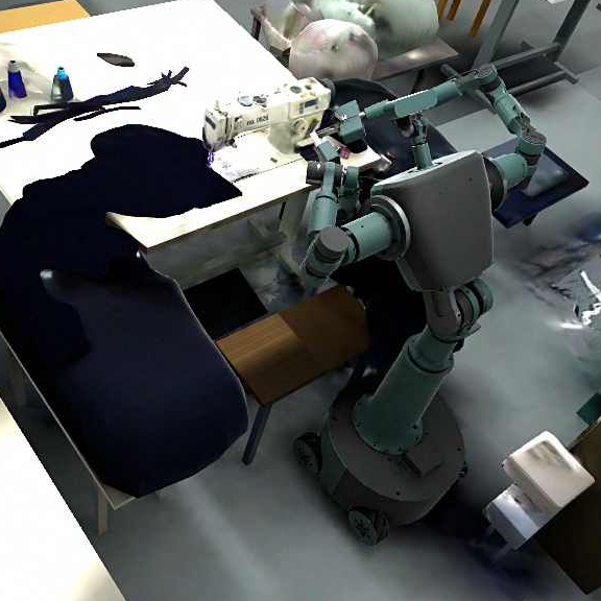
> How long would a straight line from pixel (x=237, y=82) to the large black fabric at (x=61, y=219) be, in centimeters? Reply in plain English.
roughly 96 centimetres
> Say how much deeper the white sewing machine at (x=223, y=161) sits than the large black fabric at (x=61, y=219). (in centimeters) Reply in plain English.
My estimate is 32 centimetres.
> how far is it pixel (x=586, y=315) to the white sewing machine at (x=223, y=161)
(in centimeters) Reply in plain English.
About 199 centimetres apart.
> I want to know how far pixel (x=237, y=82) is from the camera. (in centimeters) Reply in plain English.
The camera is 269 centimetres from pixel (x=237, y=82).
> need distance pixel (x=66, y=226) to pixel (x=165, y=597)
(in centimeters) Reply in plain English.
Straight line: 117 centimetres.
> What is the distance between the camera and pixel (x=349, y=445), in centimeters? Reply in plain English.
It's 237 centimetres away.
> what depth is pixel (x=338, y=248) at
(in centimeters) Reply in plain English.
Maybe 164 centimetres.
